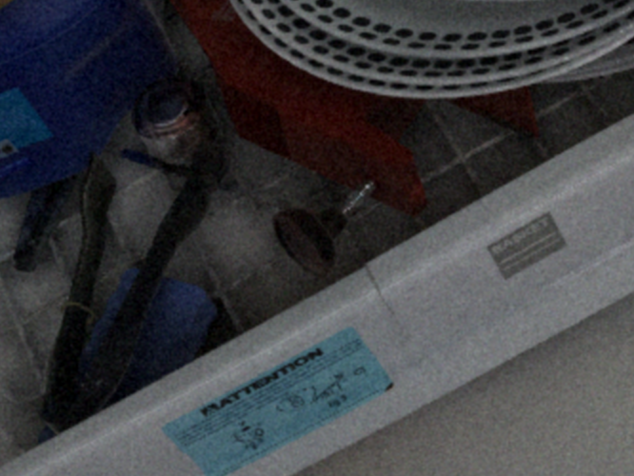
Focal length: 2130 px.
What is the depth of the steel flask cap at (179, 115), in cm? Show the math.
Physical size: about 4.0 cm
Opposite edges: (143, 140), (207, 98)
Apparent size = sqrt((207 - 143)^2 + (140 - 98)^2) = 77 px
Distance from the camera = focal length * physical size / apparent size = 2130 * 4.0 / 77 = 110.6 cm
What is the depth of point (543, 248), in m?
0.913
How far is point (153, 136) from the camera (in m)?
1.121
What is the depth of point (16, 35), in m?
1.066
